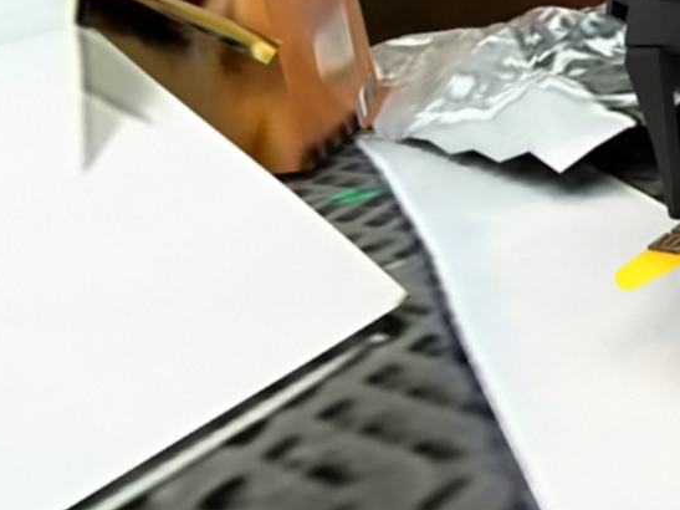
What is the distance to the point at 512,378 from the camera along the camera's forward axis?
0.402 meters

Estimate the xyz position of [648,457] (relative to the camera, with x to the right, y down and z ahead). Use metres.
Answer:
(0.117, 0.078, 0.325)

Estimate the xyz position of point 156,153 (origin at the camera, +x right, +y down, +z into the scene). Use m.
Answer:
(-0.113, -0.065, 0.599)

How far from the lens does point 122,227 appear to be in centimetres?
55.4

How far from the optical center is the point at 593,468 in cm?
32.9

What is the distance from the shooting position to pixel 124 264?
53.2cm

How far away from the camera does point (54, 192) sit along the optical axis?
0.587m

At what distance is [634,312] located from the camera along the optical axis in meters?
0.426

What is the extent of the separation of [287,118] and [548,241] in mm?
300

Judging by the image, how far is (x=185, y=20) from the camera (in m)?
0.713

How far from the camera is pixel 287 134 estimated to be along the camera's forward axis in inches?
30.04

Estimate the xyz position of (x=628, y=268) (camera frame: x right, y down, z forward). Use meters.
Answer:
(0.121, 0.006, 0.360)

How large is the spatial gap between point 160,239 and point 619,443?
303mm

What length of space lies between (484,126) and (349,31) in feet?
0.786

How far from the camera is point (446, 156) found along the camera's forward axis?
744mm
